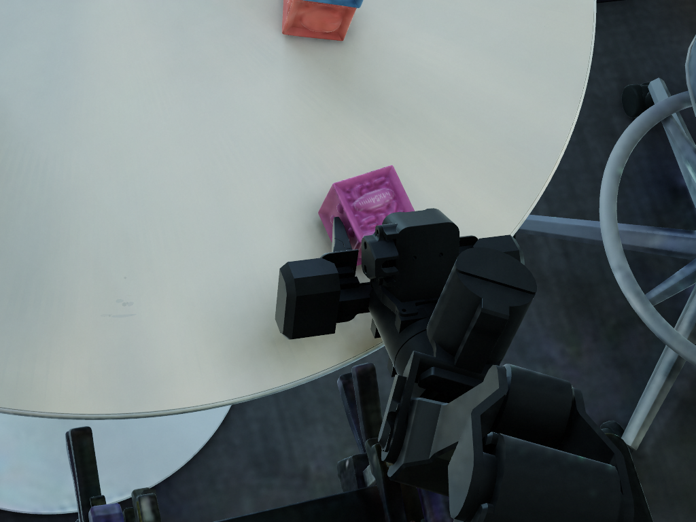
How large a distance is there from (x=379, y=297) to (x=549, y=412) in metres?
0.294

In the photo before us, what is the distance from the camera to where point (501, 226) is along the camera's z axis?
1209mm

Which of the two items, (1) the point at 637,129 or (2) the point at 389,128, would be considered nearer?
(2) the point at 389,128

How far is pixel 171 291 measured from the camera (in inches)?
44.20

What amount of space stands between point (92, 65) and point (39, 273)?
190 millimetres

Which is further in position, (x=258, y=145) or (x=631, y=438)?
(x=631, y=438)

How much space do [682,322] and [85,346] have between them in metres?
1.380

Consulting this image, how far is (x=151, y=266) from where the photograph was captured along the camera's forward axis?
3.698ft

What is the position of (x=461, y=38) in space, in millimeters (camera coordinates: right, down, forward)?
(100, -197, 1273)

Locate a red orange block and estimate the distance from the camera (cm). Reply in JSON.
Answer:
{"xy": [310, 15], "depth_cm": 121.3}

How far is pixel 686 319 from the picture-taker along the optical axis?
7.424 feet

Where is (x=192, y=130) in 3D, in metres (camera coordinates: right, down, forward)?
(-0.128, -0.108, 1.181)

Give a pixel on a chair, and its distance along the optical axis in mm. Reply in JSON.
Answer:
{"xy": [659, 108], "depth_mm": 2282}

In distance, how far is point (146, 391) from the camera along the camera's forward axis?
1.088 metres

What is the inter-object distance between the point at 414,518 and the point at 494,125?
35.6 cm

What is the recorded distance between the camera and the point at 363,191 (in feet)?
3.673

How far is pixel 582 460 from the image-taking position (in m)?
0.699

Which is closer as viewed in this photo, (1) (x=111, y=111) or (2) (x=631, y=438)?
(1) (x=111, y=111)

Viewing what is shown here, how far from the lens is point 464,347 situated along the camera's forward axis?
0.941 metres
